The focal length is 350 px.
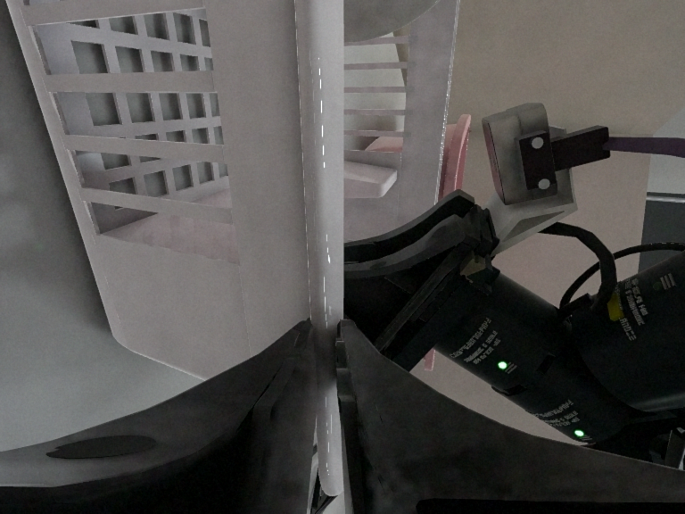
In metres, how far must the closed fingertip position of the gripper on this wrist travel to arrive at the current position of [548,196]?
0.129

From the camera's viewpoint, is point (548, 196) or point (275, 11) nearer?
point (275, 11)

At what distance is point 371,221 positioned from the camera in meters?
0.388

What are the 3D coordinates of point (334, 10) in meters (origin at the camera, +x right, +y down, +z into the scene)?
(-0.002, -0.048, 0.069)

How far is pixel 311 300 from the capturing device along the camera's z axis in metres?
0.089

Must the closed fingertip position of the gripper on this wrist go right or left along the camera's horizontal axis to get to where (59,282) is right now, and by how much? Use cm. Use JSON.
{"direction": "left", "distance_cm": 12.2}

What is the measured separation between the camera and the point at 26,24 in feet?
0.379

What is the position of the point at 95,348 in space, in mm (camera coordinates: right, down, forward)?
(-125, 47, 180)

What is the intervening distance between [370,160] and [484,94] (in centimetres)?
56.2

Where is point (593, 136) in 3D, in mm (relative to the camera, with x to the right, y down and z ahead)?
(97, -47, 137)

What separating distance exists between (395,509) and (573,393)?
0.661 feet

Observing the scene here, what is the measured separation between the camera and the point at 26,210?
143mm

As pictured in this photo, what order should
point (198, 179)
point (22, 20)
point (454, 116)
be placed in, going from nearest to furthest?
point (22, 20) → point (198, 179) → point (454, 116)

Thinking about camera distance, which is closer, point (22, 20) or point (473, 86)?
point (22, 20)

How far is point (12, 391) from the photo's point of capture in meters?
0.147

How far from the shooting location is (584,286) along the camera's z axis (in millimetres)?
823

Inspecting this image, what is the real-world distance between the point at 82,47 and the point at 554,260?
3.072 ft

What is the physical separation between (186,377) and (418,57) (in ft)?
1.064

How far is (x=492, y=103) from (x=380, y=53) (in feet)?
1.219

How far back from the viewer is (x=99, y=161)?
164 millimetres

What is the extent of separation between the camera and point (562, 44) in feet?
1.985

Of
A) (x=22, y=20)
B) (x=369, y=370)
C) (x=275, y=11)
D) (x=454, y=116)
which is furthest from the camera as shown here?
(x=454, y=116)

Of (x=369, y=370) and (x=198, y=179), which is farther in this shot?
(x=198, y=179)

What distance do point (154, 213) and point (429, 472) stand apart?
0.209m

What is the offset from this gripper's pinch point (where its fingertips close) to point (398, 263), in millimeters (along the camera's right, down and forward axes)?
(32, -14, 65)

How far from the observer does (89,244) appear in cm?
15.2

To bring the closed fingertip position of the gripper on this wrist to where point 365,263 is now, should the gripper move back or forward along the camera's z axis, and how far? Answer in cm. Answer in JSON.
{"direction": "forward", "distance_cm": 8.7}
